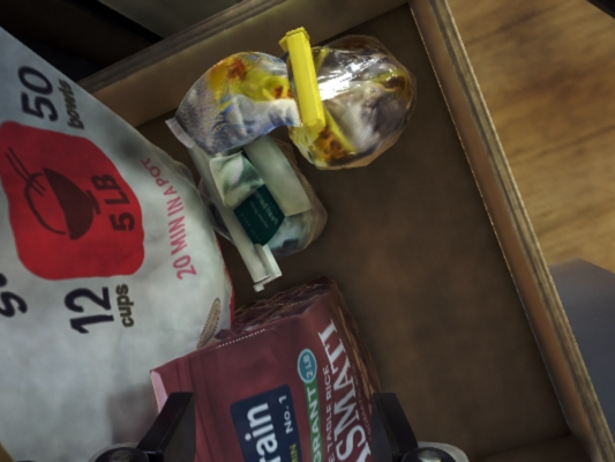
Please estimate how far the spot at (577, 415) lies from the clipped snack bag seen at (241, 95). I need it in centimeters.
Around 26 centimetres, point to point.
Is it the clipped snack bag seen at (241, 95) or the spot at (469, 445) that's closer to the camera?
The clipped snack bag seen at (241, 95) is closer.
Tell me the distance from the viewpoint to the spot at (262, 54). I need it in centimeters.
I'd estimate 29 centimetres.
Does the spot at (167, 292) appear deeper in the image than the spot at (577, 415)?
No.
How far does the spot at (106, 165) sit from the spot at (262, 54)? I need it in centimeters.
My estimate is 10 centimetres.
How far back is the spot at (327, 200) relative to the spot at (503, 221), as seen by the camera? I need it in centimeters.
Around 7 centimetres deeper.
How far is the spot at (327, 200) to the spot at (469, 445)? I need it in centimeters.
It comes to 20 centimetres.
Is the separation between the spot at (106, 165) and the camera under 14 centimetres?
No.
